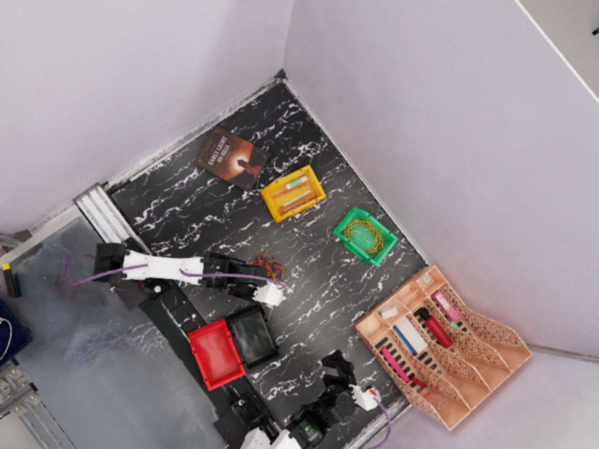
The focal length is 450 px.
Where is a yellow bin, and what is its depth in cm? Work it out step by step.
Location: (306, 171)
Endpoints: (267, 206), (318, 181)
Size in pixels = √((318 - 267)² + (206 - 181)²) = 57 px
True size ≈ 18.6 cm
Distance from the camera = focal length · true size / size in pixels = 450 · 18.6 / 57 = 146.8 cm
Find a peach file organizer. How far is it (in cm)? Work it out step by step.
Location: (453, 397)
Endpoints: (393, 292), (488, 395)
Size in pixels = √((488 - 393)² + (395 - 292)²) = 140 px
True size ≈ 42.1 cm
Distance from the camera = focal length · true size / size in pixels = 450 · 42.1 / 140 = 135.3 cm
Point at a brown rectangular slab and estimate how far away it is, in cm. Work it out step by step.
Location: (249, 159)
Endpoints: (204, 144), (260, 173)
Size in pixels = √((260 - 204)² + (173 - 144)²) = 63 px
True size ≈ 20.9 cm
Distance from the camera = focal length · true size / size in pixels = 450 · 20.9 / 63 = 149.3 cm
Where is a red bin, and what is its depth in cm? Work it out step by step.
Location: (221, 348)
Endpoints: (204, 325), (227, 382)
Size in pixels = √((227 - 204)² + (382 - 325)²) = 61 px
True size ≈ 18.6 cm
Distance from the camera = focal length · true size / size in pixels = 450 · 18.6 / 61 = 137.2 cm
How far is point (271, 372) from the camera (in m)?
1.445
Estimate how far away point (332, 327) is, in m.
1.492
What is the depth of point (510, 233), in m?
1.088
